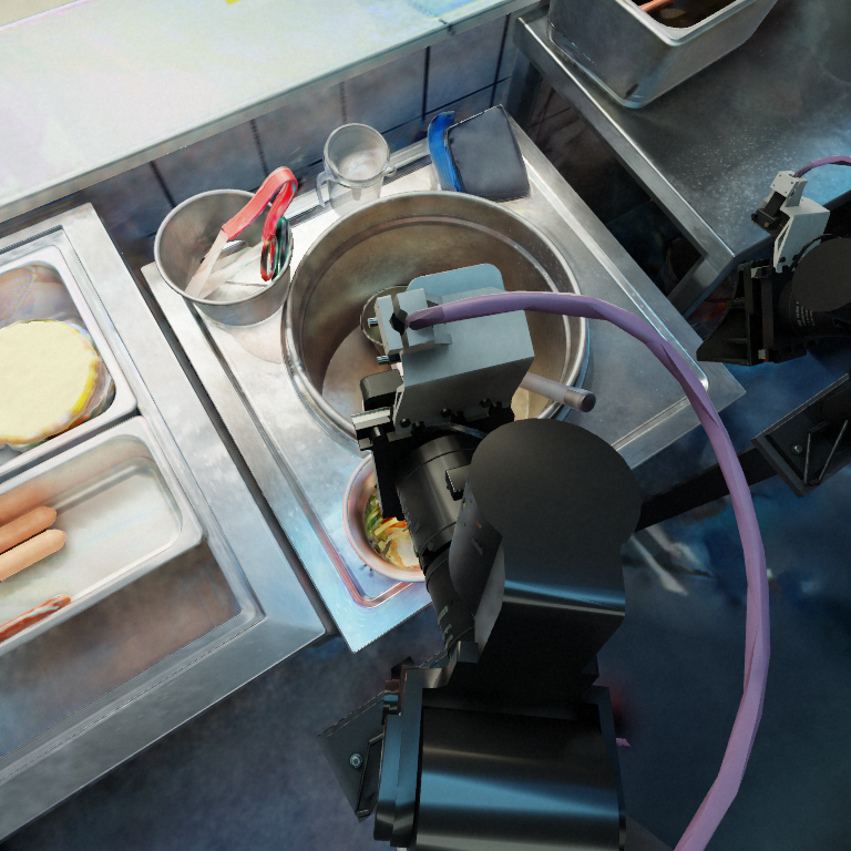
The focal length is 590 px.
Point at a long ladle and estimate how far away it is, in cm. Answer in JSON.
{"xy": [563, 392], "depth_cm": 73.7}
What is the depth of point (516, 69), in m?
0.979
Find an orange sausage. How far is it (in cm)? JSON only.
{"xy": [49, 542], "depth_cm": 66.6}
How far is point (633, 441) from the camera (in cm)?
80.0
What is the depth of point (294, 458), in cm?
77.6
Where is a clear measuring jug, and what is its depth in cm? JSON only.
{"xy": [347, 145], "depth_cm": 83.8}
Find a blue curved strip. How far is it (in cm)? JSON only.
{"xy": [437, 153], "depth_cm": 91.5}
